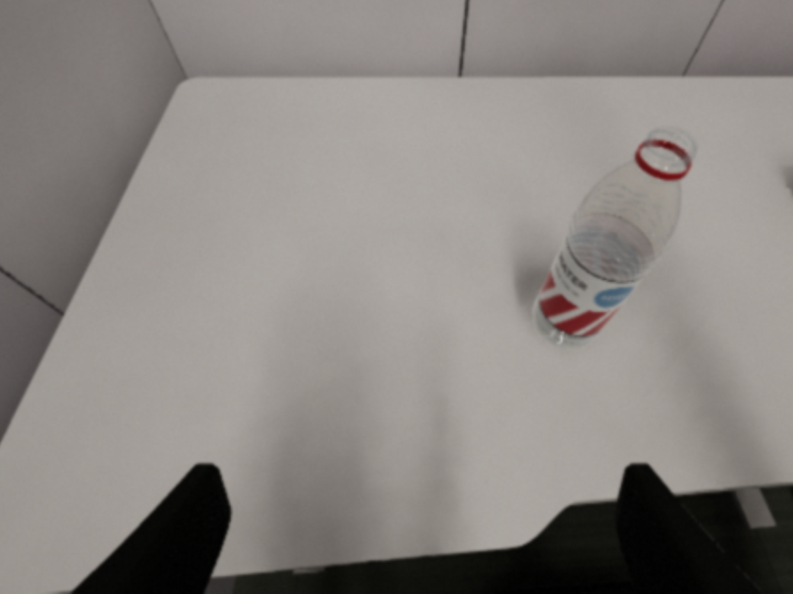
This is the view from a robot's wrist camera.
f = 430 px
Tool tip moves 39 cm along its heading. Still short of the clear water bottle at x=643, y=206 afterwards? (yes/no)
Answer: No.
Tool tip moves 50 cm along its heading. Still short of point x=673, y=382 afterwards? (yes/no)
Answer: No.
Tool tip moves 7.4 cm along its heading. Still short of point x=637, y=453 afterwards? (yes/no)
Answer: Yes.
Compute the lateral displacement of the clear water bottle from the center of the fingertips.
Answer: Right: 12.7 cm.
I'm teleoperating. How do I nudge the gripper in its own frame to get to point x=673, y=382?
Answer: Right: 21.7 cm, down: 17.4 cm, forward: 22.6 cm.
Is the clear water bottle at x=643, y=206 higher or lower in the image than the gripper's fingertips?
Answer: Higher.
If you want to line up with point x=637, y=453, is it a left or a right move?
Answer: Right.
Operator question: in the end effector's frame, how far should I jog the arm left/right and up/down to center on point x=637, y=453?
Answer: Right: 16.8 cm, down: 20.0 cm.
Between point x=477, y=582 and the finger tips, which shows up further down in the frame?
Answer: Point x=477, y=582.
